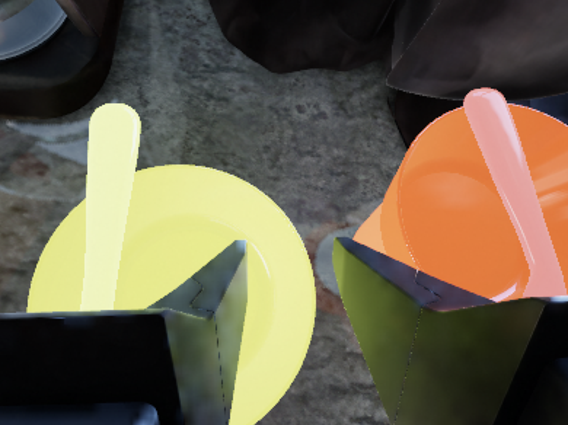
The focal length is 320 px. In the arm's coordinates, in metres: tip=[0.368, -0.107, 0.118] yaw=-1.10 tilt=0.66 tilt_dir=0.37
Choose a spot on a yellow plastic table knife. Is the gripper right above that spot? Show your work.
Yellow plastic table knife: pixel (105, 144)
Spot straight below the gripper: (270, 270)
Gap right in the picture ≈ -0.075 m
Gap up in the picture ≈ 0.052 m
Picture right, in the arm's axes = (cos(yaw), sin(yaw)) = (cos(-1.10), sin(-1.10)) = (0.454, -0.891)
Picture up, in the arm's axes = (-sin(yaw), cos(yaw)) = (0.891, 0.454)
Move = gap right × picture right + gap up × picture up = -0.075 × (0.454, -0.891) + 0.052 × (0.891, 0.454) = (0.012, 0.090) m
New position = tip + move = (0.368, -0.107) + (0.012, 0.090) = (0.380, -0.017) m
Length of the move = √(0.012² + 0.090²) = 0.091 m
Lined up (within 0.02 m)? 0.091 ≥ 0.02, so no
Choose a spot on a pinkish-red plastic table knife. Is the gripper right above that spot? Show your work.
Pinkish-red plastic table knife: pixel (520, 203)
Spot straight below the gripper: (270, 270)
Gap right in the picture ≈ 0.112 m
Gap up in the picture ≈ 0.024 m
Picture right, in the arm's axes = (cos(yaw), sin(yaw)) = (cos(-1.10), sin(-1.10)) = (0.454, -0.891)
Picture up, in the arm's axes = (-sin(yaw), cos(yaw)) = (0.891, 0.454)
Move = gap right × picture right + gap up × picture up = 0.112 × (0.454, -0.891) + 0.024 × (0.891, 0.454) = (0.072, -0.089) m
New position = tip + move = (0.368, -0.107) + (0.072, -0.089) = (0.440, -0.196) m
Length of the move = √(0.072² + (-0.089)²) = 0.114 m
Lined up (within 0.02 m)? 0.114 ≥ 0.02, so no
